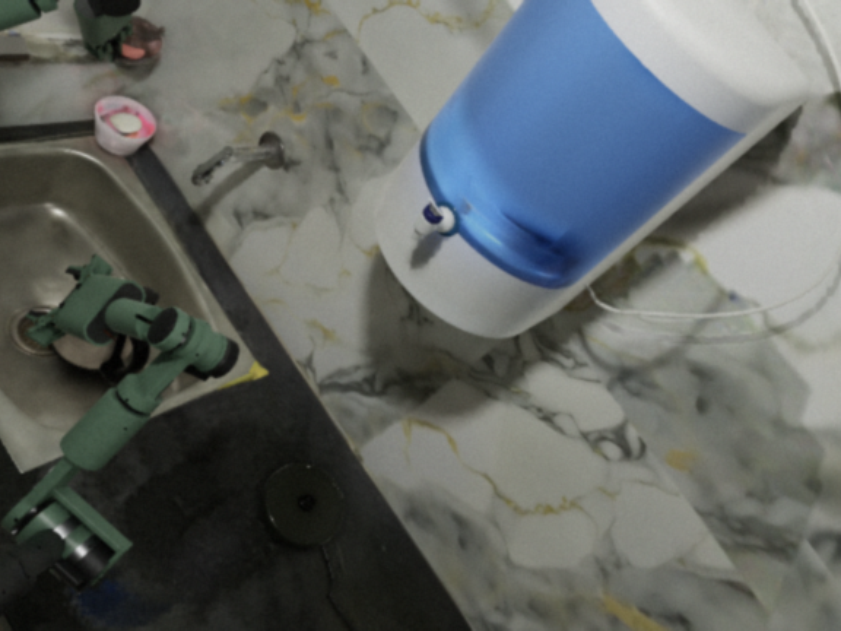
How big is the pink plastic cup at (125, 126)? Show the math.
Physical size ≈ 12.4 cm
Endpoints: (125, 96), (125, 154)
Size in pixels = 154 - 96 = 58 px
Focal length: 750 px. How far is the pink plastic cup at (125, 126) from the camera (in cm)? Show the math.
Distance = focal length * physical size / size in pixels = 750 * 12.4 / 58 = 160.3 cm
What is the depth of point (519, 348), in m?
1.230
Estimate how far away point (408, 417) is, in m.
1.424
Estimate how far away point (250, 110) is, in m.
1.421
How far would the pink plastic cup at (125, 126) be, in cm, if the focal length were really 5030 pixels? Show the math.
Distance = focal length * physical size / size in pixels = 5030 * 12.4 / 58 = 1075.4 cm
